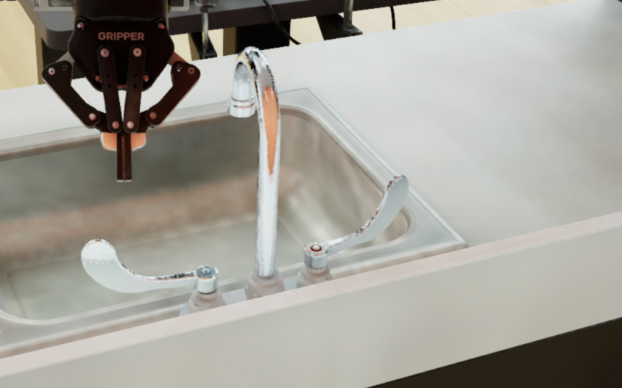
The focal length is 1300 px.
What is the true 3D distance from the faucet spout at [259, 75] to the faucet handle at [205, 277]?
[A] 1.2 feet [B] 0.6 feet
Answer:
[B] 0.6 feet
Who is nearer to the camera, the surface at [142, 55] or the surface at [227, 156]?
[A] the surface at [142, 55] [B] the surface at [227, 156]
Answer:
[A] the surface at [142, 55]
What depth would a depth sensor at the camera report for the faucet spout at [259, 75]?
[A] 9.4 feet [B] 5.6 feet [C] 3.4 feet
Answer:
[C] 3.4 feet
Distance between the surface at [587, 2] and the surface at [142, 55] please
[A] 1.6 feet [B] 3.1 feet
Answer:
[B] 3.1 feet
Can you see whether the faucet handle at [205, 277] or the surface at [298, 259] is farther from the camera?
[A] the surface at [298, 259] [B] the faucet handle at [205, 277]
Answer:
[A] the surface at [298, 259]
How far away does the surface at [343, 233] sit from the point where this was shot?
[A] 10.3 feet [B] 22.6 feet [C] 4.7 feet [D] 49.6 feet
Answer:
[C] 4.7 feet
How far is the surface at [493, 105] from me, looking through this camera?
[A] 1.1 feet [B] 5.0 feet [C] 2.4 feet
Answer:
[B] 5.0 feet
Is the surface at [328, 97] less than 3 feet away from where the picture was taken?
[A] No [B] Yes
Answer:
[A] No
